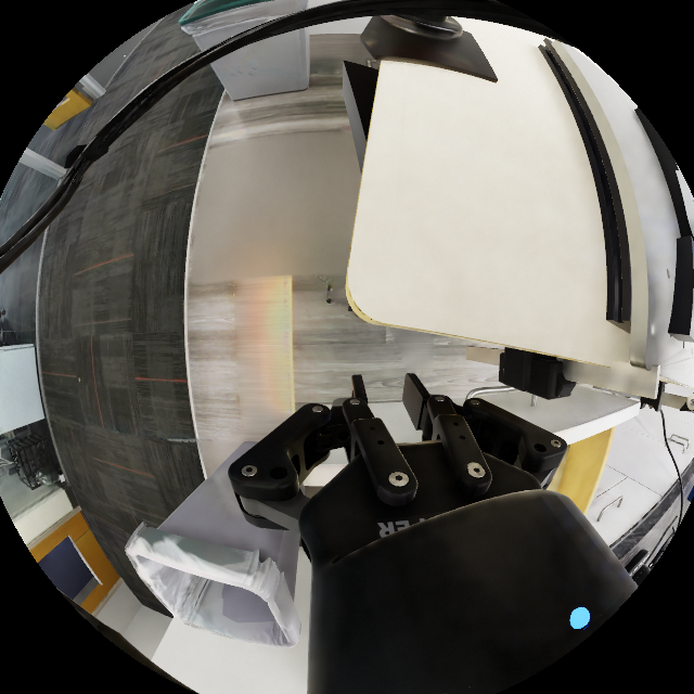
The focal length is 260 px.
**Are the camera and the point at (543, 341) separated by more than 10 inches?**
no

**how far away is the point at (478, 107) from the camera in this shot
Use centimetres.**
about 9.1 centimetres

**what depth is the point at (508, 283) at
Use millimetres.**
about 99 millimetres

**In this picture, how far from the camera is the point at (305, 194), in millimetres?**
about 979 millimetres

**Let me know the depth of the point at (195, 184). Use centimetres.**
about 95.4 centimetres

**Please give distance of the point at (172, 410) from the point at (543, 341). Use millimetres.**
about 1357 millimetres

